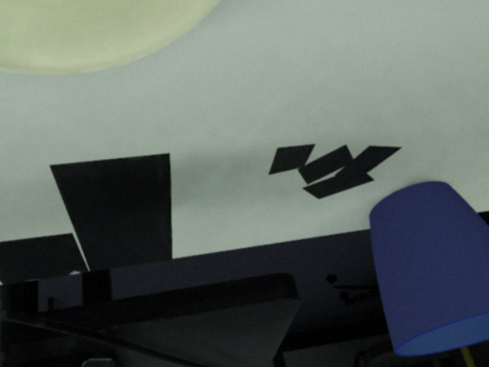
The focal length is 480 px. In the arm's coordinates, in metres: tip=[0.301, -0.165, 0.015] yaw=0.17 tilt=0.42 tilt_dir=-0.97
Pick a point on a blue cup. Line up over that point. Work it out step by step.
Blue cup: at (437, 300)
Spot straight below the gripper: (220, 77)
Gap right in the picture ~ 0.092 m
Gap up in the picture ~ -0.095 m
Picture right, in the arm's axes = (cos(yaw), sin(yaw)) = (cos(0.17), sin(0.17)) = (0.986, 0.169)
Picture up, in the arm's axes = (-sin(yaw), cos(yaw)) = (-0.169, 0.986)
Move = gap right * picture right + gap up * picture up = 0.092 * (0.986, 0.169) + (-0.095) * (-0.169, 0.986) = (0.107, -0.078) m
Target = tip + move = (0.301, -0.165) + (0.107, -0.078) = (0.408, -0.243) m
Length of the move = sqrt(0.107**2 + (-0.078)**2) = 0.132 m
Lined up before moving (within 0.02 m)? 0.132 >= 0.02, so no
